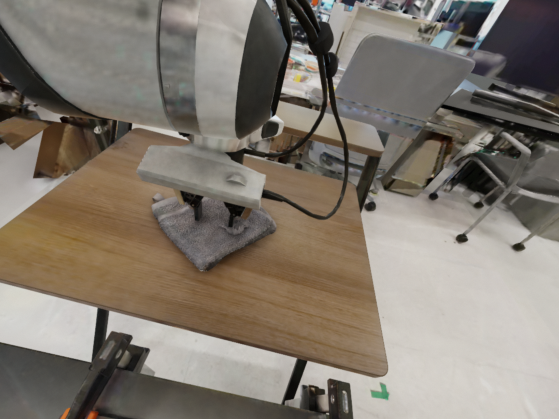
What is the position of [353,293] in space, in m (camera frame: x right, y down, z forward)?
(0.127, 0.150, 0.395)

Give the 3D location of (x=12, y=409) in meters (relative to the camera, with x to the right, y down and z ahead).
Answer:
(-0.270, 0.204, 0.194)

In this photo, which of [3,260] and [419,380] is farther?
[419,380]

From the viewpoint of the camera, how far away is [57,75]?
0.12 meters

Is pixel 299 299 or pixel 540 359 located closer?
pixel 299 299

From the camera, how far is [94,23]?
0.364ft

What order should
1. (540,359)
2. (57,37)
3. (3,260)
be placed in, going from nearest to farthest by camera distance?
(57,37) < (3,260) < (540,359)

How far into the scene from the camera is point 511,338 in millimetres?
1260

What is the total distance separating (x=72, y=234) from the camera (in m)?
0.34

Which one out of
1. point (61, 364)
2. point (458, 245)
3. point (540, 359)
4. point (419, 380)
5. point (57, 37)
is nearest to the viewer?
point (57, 37)

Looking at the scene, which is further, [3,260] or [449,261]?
[449,261]

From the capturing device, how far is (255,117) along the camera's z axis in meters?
0.16

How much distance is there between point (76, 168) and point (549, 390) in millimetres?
2814

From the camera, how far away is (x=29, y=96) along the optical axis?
131 mm

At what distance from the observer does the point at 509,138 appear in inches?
58.25

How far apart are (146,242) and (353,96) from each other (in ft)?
3.48

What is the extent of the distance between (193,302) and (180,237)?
0.369 feet

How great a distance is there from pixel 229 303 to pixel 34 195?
1540 mm

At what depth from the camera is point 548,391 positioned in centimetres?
110.6

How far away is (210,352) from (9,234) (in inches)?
30.58

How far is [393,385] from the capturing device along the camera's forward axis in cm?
94.9

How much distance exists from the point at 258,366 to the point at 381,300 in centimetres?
73.6

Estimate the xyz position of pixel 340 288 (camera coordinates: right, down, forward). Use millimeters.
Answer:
(105, 141, 396)
